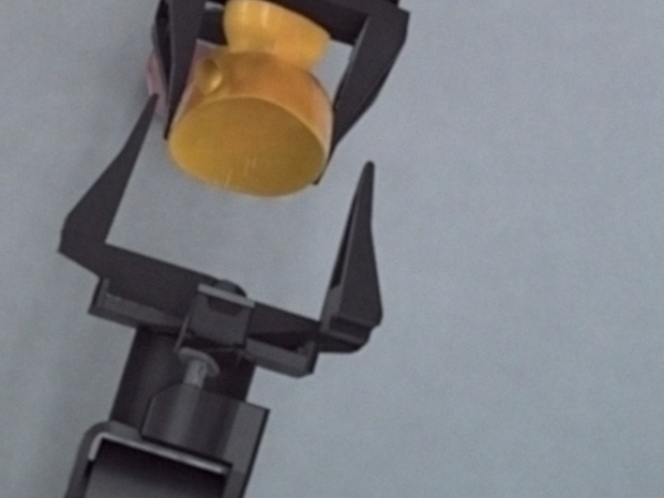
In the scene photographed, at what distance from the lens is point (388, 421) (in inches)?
47.88

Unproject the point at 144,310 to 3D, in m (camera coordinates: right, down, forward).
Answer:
(-0.081, 0.026, 0.990)

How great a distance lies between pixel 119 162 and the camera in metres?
1.005

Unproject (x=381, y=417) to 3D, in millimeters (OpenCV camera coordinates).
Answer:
(26, 89, 1217)

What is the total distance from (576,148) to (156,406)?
0.370 metres

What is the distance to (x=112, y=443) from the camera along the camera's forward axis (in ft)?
3.294

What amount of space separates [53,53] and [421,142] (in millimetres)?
213

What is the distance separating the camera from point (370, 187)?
3.376ft

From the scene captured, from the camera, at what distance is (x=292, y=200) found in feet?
4.115

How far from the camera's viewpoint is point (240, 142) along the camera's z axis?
1105 mm

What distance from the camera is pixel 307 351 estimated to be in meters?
0.998

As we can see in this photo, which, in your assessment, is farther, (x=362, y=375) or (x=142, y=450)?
(x=362, y=375)

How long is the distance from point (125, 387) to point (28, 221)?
0.267 meters

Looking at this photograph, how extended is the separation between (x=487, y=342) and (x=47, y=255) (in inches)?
9.58

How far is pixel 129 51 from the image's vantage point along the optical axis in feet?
4.203

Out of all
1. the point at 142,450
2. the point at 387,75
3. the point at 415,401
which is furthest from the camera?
the point at 415,401

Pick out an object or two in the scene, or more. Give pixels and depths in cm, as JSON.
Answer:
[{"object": "yellow soap dish", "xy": [244, 108], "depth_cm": 108.8}]

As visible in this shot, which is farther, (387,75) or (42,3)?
(42,3)
